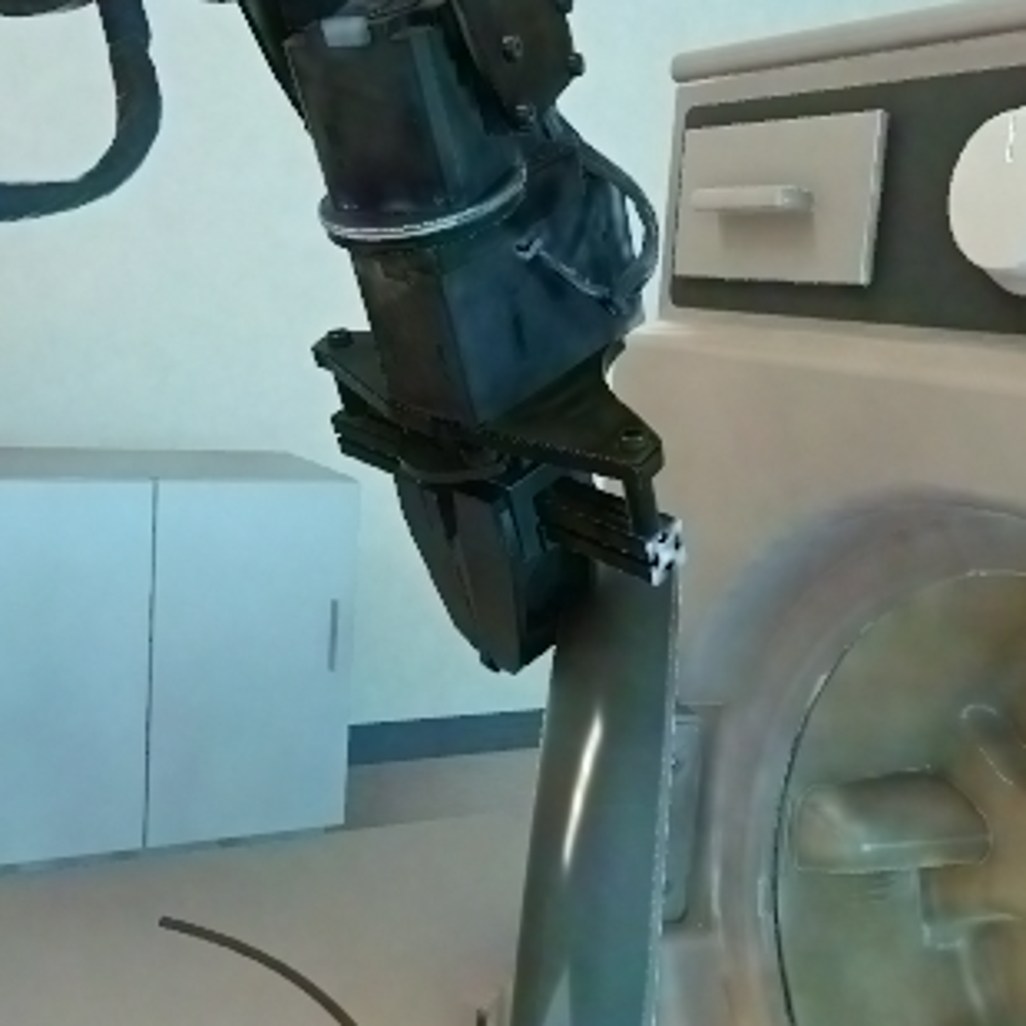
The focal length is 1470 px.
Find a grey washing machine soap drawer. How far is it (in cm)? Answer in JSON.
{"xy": [809, 186], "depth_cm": 45.1}
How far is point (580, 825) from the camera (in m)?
0.279
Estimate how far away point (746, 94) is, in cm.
49.1
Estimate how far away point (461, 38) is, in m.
0.257
